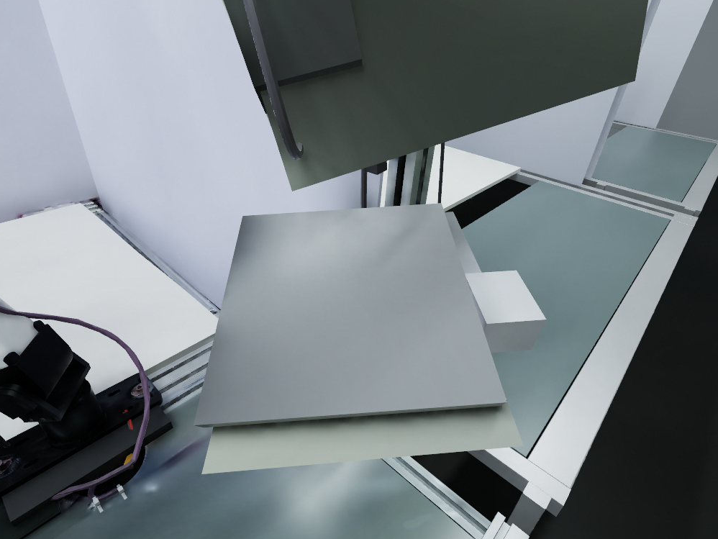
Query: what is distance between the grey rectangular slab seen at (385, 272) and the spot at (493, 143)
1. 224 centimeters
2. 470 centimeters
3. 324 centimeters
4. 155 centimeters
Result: 4.
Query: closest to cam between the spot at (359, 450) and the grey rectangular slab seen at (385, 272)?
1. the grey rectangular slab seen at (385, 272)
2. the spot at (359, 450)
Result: 2.
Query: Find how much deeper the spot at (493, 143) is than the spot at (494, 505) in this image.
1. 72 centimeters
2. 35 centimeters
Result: 2.
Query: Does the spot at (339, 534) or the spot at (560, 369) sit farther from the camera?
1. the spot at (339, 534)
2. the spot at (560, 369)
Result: 2.
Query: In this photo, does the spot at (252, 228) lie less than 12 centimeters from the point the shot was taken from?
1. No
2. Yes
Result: 1.
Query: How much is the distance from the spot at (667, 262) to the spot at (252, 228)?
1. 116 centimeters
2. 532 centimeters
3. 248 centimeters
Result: 1.
